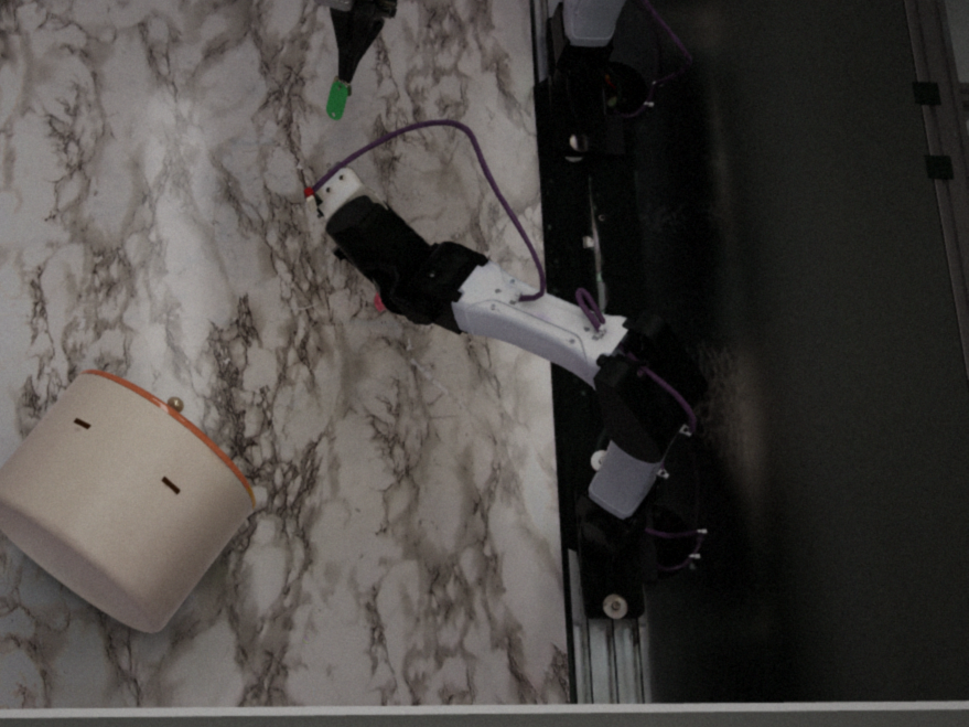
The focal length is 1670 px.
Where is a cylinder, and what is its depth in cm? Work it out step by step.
Location: (129, 553)
Opposite edges: (38, 423), (209, 565)
Size in the image = √((209 - 38)² + (565 - 423)²) = 222 px
True size ≈ 23.5 cm
Distance = focal length × true size / size in the image = 1670 × 23.5 / 222 = 176.8 cm
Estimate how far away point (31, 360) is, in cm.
198.9
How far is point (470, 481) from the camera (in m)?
1.997
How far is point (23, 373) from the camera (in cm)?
198.2
